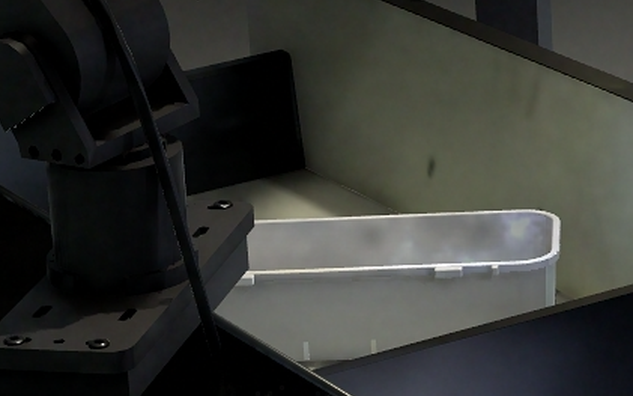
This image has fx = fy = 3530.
- Please report the distance between the lens and the spot at [20, 365]. Reply in plain English.
- The distance between the lens and the spot at [20, 365] is 1.53 m.
- Could you tell me how far apart the spot at [614, 217] and the spot at [164, 59] really are? Reply in plain English.
- In the real scene, the spot at [614, 217] and the spot at [164, 59] are separated by 0.56 m, point to point.
- How distant is the spot at [426, 383] from the spot at [20, 365]? Reply in plain English.
- Measured in 3D, the distance from the spot at [20, 365] to the spot at [426, 383] is 0.43 m.
